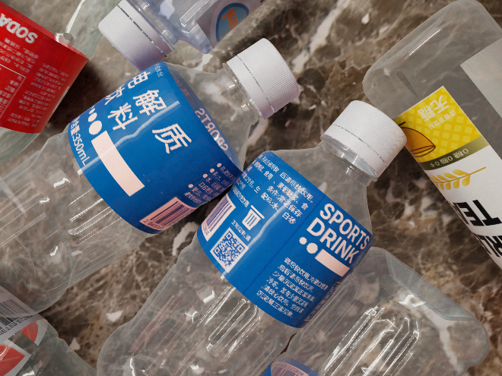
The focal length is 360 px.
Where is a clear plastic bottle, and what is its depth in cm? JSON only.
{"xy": [43, 205], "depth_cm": 13.7}
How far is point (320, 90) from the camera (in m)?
0.195
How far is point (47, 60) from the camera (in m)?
0.157
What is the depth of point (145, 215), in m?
0.144
